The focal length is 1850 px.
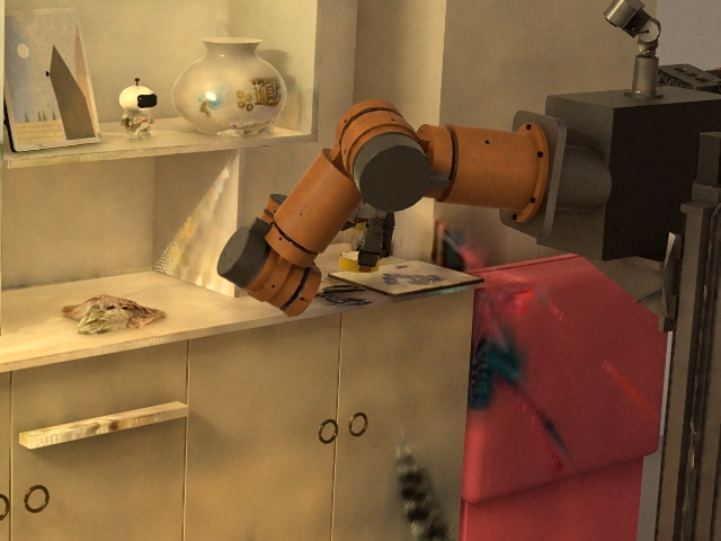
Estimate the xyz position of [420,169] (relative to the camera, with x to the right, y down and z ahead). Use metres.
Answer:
(0.097, -0.163, 2.982)

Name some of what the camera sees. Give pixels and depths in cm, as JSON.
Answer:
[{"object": "pink brown cloth", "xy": [140, 317], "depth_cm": 340.0}, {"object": "white figurine", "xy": [134, 122], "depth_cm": 346.7}, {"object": "metal scissors", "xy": [331, 299], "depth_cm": 362.2}, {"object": "round white container", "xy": [228, 106], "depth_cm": 352.6}]

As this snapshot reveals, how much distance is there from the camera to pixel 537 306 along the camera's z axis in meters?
3.99

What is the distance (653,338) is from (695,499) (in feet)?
3.56

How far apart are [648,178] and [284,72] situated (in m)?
0.86

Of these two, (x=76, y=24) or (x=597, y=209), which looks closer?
(x=597, y=209)

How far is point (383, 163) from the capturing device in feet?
9.71

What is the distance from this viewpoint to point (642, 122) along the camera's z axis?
3.15 m

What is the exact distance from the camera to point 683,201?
3.27m

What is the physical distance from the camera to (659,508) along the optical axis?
10.676ft

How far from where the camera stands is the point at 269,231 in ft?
10.36

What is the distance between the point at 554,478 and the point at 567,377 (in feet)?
0.78

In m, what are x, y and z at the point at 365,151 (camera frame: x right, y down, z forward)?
(0.008, -0.191, 2.973)

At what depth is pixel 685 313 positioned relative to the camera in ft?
10.36

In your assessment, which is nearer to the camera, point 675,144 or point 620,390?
point 675,144

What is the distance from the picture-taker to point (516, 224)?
3159mm

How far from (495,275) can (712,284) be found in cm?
92.2

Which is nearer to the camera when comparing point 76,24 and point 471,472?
point 76,24
